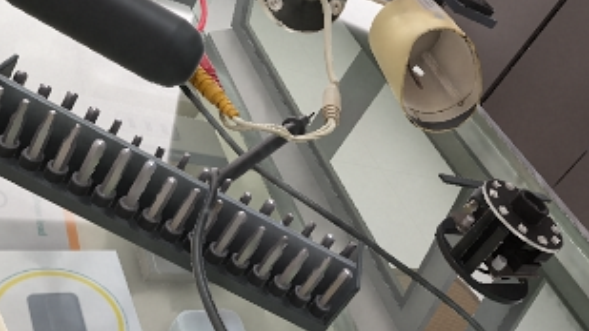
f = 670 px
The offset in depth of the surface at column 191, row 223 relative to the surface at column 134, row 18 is -5.1 centimetres.
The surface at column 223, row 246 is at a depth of 23.7 centimetres.
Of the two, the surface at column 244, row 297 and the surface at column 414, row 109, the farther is the surface at column 414, row 109.
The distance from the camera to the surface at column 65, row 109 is 23.1 centimetres.
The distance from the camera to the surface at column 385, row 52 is 45.4 centimetres.
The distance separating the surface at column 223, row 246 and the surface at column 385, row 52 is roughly 25.7 centimetres.
